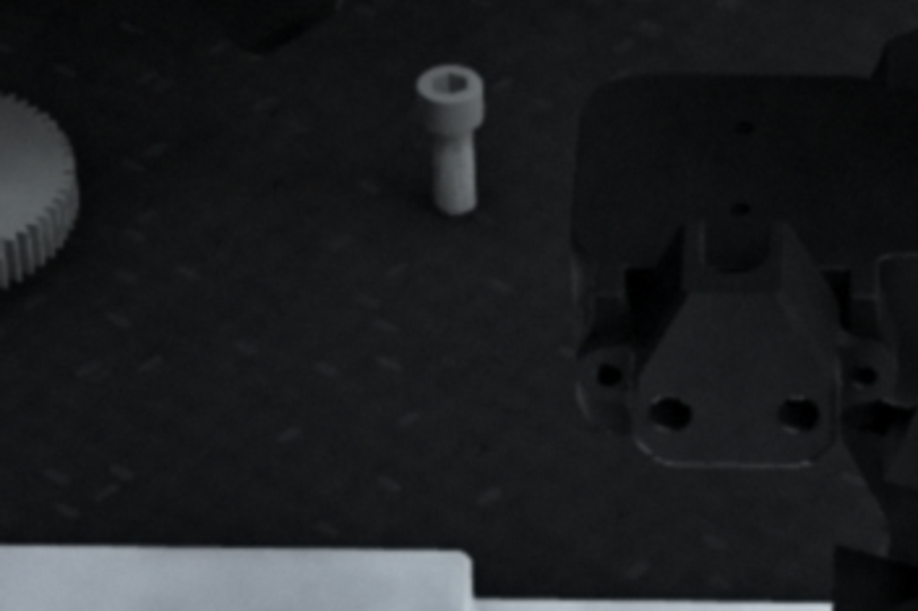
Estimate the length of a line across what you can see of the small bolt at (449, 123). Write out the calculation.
Physical size ≈ 3.0 cm
Edges: (449, 65), (449, 214)
Size in pixels = 214 - 65 = 149 px
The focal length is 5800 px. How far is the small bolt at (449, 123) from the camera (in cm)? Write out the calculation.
Depth = focal length × physical size / size in pixels = 5800 × 3.0 / 149 = 116.8 cm
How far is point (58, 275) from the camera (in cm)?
113.2
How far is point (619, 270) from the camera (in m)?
0.819
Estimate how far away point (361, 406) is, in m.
1.102
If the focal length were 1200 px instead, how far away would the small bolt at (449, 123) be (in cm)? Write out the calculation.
Depth = focal length × physical size / size in pixels = 1200 × 3.0 / 149 = 24.2 cm
